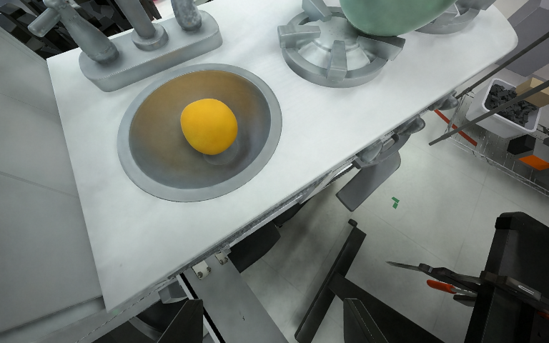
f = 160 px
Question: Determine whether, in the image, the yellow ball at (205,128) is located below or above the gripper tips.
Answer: Above.

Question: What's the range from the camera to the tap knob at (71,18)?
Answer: 14 cm.

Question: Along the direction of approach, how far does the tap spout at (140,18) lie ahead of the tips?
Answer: 9 cm.

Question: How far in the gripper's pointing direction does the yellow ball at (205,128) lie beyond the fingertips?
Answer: 10 cm.

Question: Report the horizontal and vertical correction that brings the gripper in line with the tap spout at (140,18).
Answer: Left by 13 cm, up by 22 cm.

